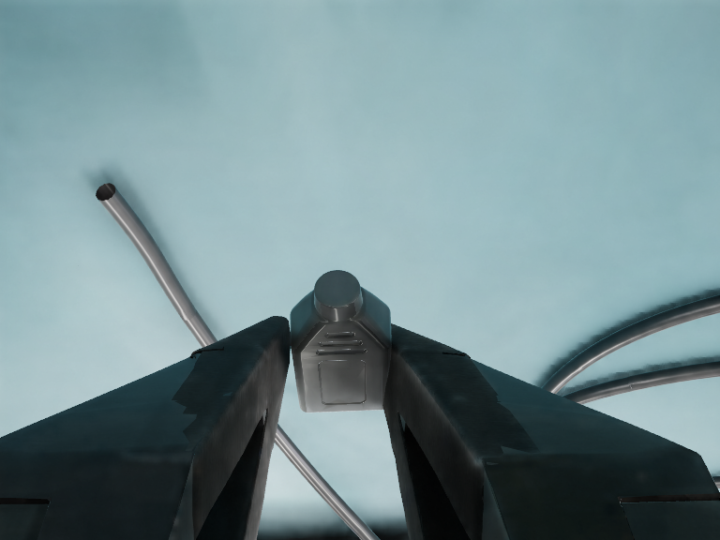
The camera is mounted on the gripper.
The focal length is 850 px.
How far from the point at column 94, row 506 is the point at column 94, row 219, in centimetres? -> 14.7 centimetres
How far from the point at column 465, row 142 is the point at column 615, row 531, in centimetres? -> 12.7 centimetres
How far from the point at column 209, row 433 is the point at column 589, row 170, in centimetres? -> 13.6 centimetres
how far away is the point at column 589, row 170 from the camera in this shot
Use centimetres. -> 20.6 centimetres
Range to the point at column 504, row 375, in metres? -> 0.129 metres
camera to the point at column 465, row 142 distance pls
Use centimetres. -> 19.8 centimetres
